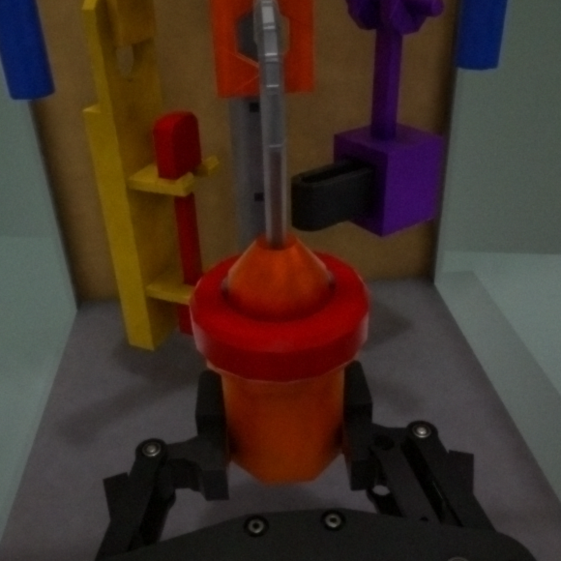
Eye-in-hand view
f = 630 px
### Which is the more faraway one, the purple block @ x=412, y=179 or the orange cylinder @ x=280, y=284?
purple block

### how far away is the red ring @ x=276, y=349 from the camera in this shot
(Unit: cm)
13

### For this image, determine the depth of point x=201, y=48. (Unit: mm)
272

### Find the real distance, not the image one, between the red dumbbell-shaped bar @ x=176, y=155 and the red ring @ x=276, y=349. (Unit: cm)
11

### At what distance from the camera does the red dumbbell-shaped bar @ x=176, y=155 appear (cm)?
22

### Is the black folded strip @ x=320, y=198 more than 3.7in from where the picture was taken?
yes

